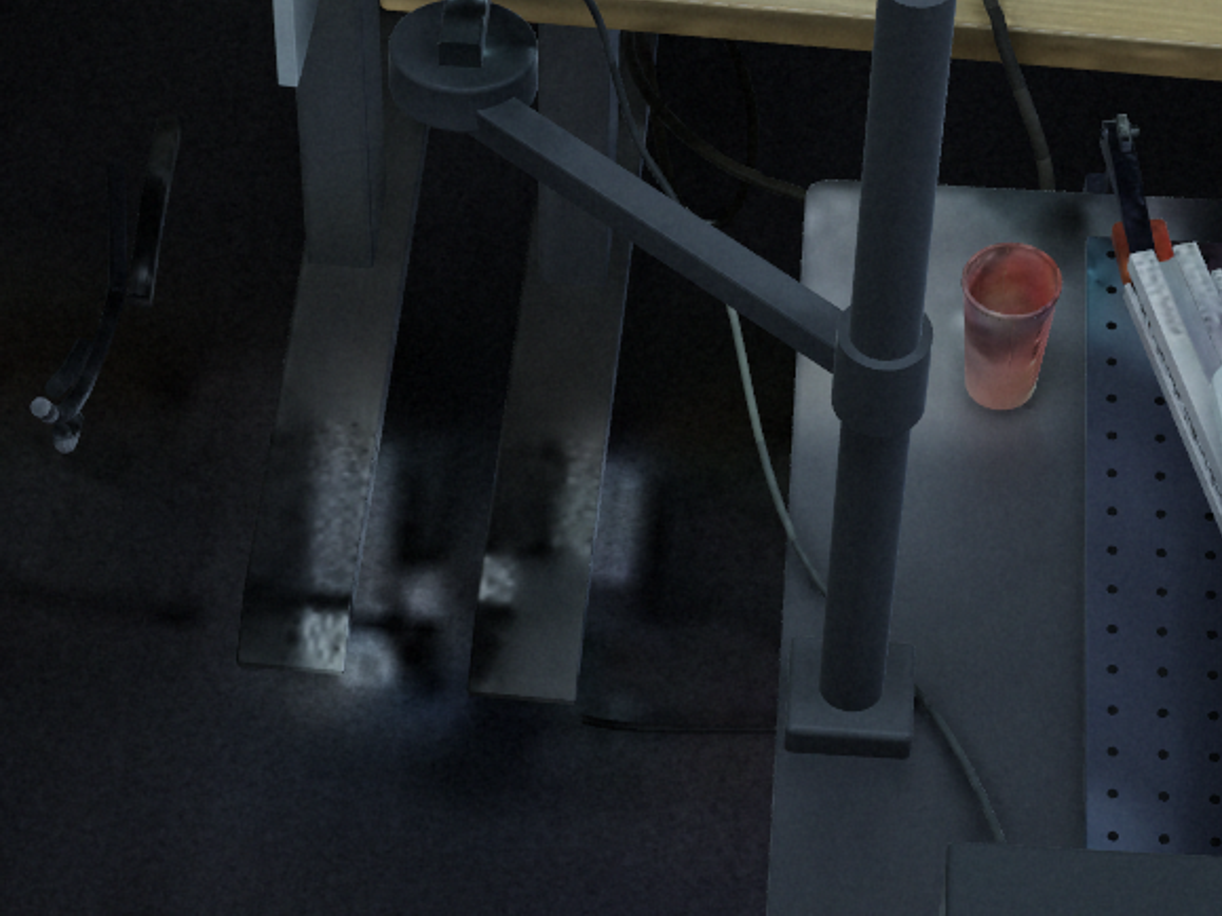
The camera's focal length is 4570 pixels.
Would the red cup make it through a 0.076 metres-wide passage? (Y/N)
Answer:
Y
What is the depth value of the dark cable at pixel (1041, 155)? Answer in m. Reply in plain English.
Answer:
The camera's distance to the dark cable at pixel (1041, 155) comes out to 2.58 metres.
Please compute the straight-line distance between the red cup at pixel (995, 328) and the dark cable at pixel (1041, 155). Answer in m. Reply in plain English.
Answer:
Between the red cup at pixel (995, 328) and the dark cable at pixel (1041, 155), the distance is 0.23 metres.
